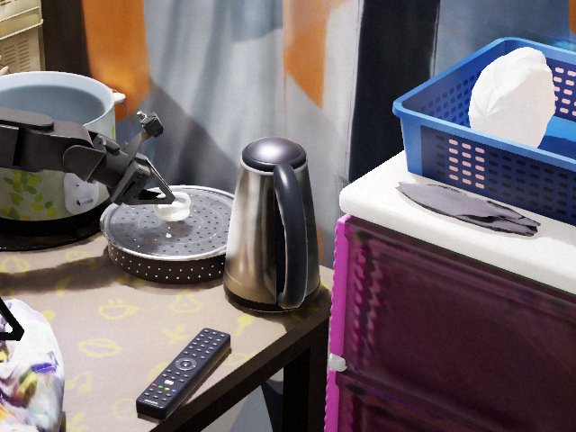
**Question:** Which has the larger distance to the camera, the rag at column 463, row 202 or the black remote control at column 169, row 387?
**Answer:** the black remote control

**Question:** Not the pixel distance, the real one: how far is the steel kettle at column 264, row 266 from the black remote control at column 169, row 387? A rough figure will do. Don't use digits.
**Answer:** twenty-six centimetres

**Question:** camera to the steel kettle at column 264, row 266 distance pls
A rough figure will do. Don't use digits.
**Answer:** one hundred ninety-five centimetres

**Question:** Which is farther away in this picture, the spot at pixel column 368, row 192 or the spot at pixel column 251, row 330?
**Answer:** the spot at pixel column 251, row 330

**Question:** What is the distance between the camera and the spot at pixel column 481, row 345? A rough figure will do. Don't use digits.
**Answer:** one hundred fifty-one centimetres

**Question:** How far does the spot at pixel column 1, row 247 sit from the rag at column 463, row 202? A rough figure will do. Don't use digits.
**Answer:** ninety-two centimetres

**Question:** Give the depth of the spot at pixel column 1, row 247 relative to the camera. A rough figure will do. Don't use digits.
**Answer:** two hundred fifteen centimetres

